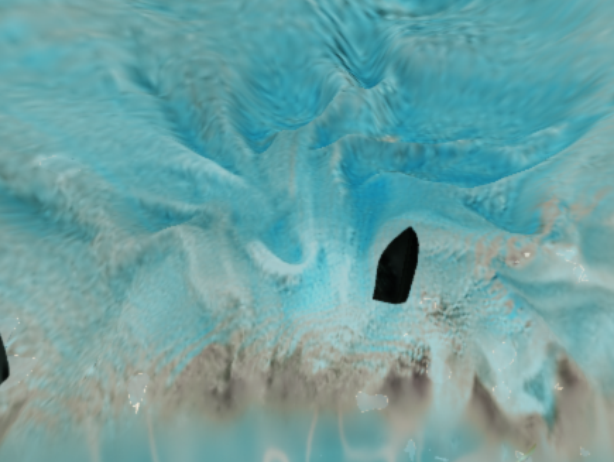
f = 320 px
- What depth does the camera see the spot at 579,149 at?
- Approx. 6.2 cm
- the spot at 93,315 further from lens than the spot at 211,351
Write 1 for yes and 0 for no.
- 0
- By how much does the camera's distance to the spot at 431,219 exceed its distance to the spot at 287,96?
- Approx. 4.8 cm
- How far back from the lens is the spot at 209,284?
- Approx. 10.8 cm
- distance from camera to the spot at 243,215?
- Approx. 9.4 cm
